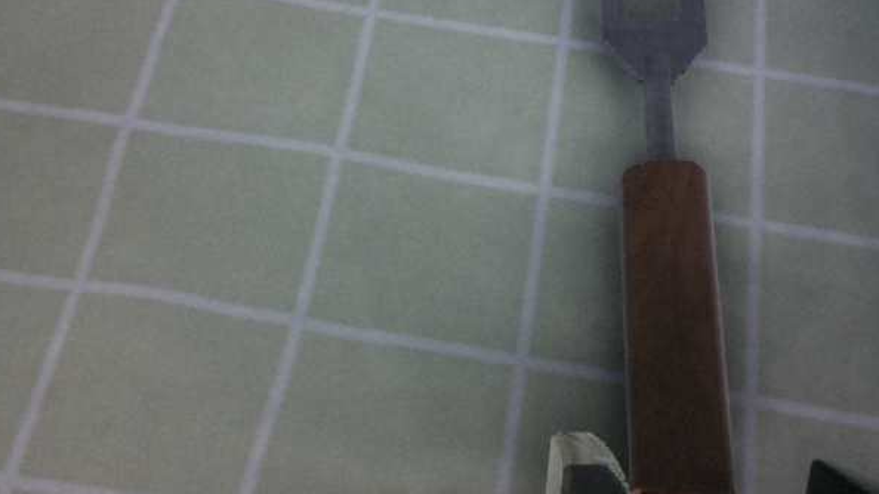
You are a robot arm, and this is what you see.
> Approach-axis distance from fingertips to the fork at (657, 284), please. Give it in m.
0.025 m
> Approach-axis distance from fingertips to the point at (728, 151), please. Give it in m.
0.059 m
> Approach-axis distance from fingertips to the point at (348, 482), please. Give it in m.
0.018 m
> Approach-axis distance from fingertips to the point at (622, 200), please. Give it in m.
0.043 m
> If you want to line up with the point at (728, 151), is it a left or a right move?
right
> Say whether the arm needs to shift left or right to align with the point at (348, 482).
left
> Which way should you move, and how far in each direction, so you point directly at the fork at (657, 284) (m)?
left by 0.000 m; up by 0.025 m
